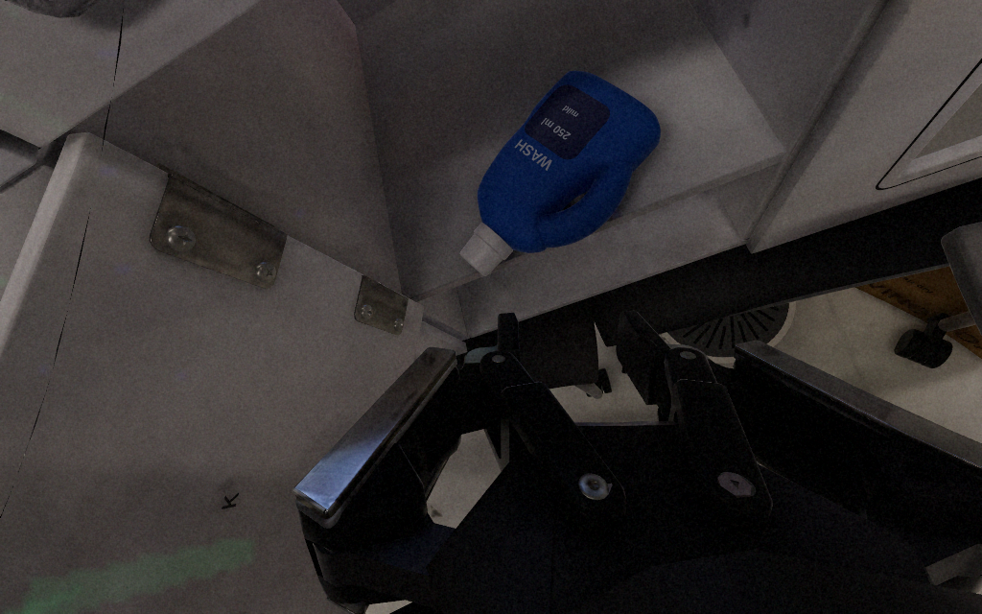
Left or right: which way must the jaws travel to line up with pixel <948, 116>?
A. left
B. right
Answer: B.
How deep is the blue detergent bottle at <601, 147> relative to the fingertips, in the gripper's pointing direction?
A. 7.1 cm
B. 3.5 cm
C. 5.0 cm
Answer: A.
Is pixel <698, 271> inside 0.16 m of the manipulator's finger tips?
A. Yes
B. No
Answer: B.
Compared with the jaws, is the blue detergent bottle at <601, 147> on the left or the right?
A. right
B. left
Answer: A.
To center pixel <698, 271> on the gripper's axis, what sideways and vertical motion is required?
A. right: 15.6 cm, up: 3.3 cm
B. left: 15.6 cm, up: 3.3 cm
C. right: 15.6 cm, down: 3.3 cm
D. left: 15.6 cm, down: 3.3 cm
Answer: C.
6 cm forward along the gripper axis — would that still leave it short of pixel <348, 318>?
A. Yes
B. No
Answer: B.
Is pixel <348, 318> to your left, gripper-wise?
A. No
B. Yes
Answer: B.
